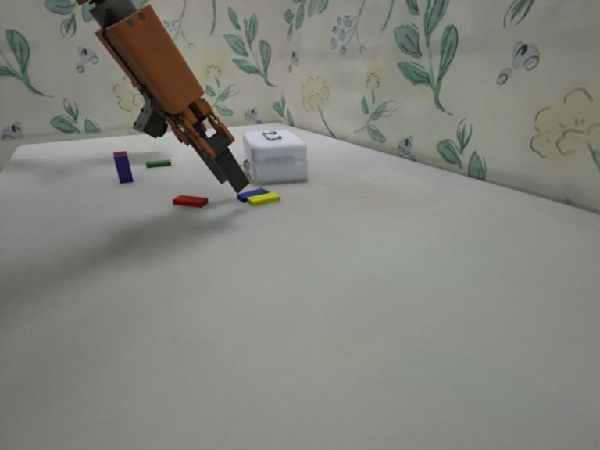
The offset in depth of the purple domino at (120, 161) relative to the yellow domino at (252, 202) is 66 mm.
The camera is separated from the red domino at (177, 201) by 423 mm.
Of the white lock box at (266, 158) and the point at (515, 217), the shallower in depth is the point at (515, 217).
The point at (466, 431) lies at roughly 165 mm from the camera.
Between the yellow domino at (252, 202) and the point at (336, 207), the distance is 112 mm.
The 3D distance between the point at (403, 246) and the purple domino at (120, 161) comes to 431 mm.
From where the picture was taken, the point at (337, 330) is about 227 mm away.
